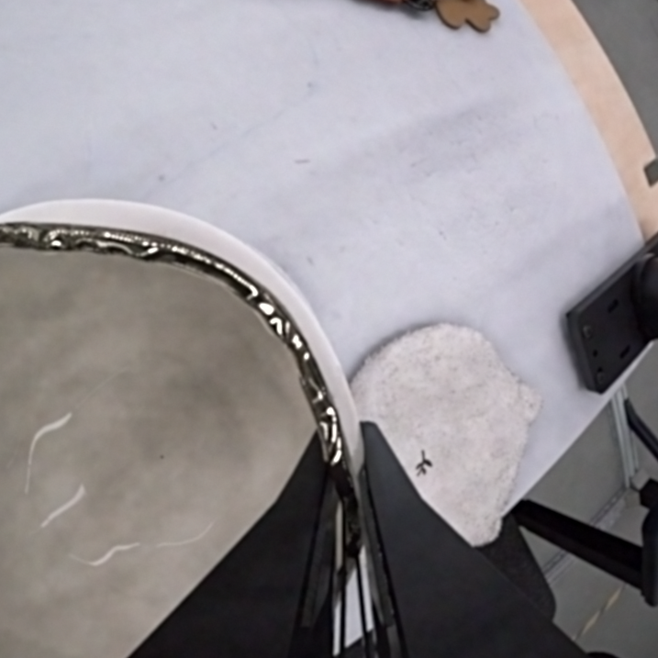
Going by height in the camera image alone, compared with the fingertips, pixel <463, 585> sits lower.
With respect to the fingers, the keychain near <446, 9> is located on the right.
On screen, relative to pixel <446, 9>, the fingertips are lower.
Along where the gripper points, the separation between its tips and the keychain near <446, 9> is 24 centimeters.
